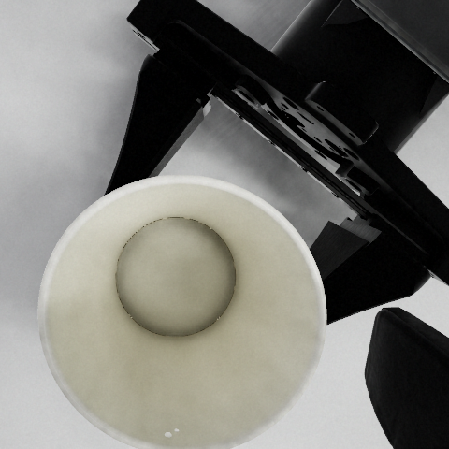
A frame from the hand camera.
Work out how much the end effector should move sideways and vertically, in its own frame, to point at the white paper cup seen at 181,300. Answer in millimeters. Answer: You'd move 3 millimeters to the right and 41 millimeters down.
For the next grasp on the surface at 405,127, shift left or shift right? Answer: Right for the surface at 405,127.
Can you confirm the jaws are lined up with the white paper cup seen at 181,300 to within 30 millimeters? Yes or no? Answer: No.
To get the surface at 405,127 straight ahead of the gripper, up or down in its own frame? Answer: For pointing at the surface at 405,127, the required vertical shift in gripper coordinates is up.
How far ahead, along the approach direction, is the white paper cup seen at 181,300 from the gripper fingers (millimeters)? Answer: Approximately 80 millimeters.
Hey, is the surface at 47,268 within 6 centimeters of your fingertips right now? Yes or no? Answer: Yes.
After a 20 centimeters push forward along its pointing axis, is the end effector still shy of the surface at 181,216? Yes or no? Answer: No.
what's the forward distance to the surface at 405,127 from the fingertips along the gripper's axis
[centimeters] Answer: Looks like 5.6 centimeters.
